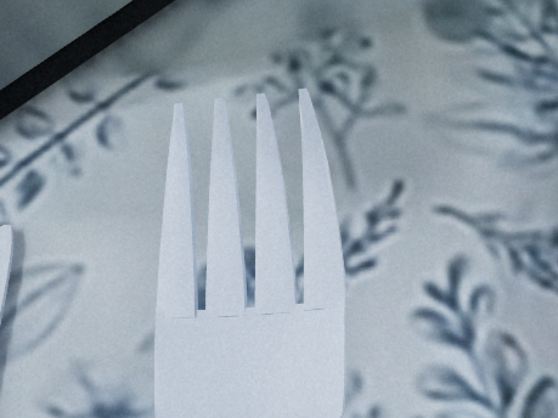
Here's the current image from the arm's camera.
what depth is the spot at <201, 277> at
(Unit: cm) The camera is 17.1 centimetres from the spot at <201, 277>.
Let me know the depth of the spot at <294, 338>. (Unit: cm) I'd estimate 10.5 centimetres.
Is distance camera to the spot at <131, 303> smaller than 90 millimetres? No.
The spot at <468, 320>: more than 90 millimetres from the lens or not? Yes.
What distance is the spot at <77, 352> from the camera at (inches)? 6.5 inches, roughly.
